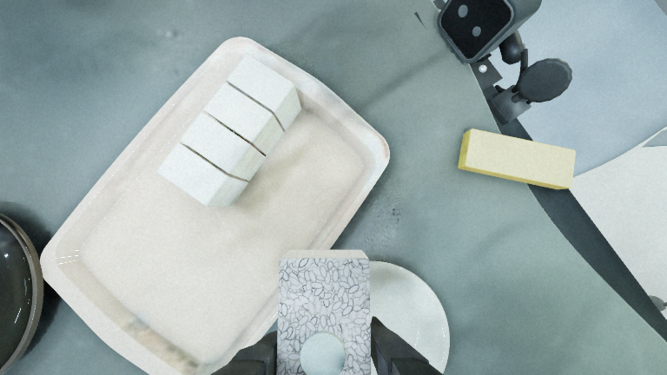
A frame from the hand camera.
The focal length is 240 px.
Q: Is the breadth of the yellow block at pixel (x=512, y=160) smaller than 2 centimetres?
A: No
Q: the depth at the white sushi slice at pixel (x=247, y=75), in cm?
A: 14.4 centimetres
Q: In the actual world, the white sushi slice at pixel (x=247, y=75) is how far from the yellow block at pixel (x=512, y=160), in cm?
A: 18.9 centimetres
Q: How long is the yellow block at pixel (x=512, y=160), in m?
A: 0.080 metres
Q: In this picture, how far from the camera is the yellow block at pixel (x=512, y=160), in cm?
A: 17.1 centimetres
